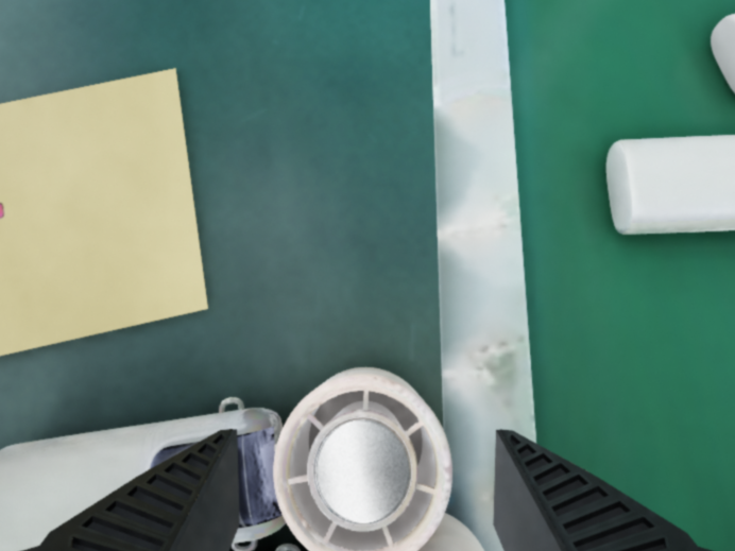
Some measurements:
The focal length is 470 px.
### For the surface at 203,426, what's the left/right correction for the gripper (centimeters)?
5.7 cm to the left or so.

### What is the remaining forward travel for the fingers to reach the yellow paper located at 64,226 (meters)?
About 0.089 m along the axis.

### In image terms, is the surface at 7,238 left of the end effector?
Yes.

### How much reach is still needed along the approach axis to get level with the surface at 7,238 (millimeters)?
Approximately 87 mm.

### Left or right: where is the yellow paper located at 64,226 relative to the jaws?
Going by the photo, left.

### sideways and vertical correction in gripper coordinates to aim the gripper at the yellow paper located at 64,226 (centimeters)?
Shift 13.8 cm to the left and 5.8 cm up.

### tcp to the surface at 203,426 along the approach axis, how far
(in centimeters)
3.1 cm more.

